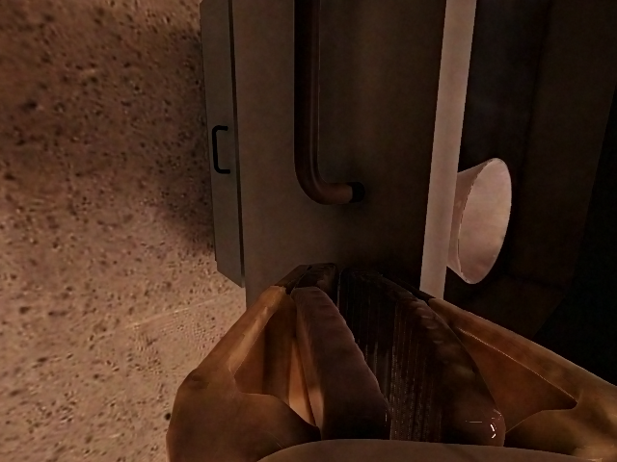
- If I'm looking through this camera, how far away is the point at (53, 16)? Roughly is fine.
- 55 cm.
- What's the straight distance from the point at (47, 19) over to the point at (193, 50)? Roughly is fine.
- 27 cm.
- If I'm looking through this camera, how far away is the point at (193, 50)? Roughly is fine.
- 71 cm.
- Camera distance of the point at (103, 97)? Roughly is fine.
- 62 cm.
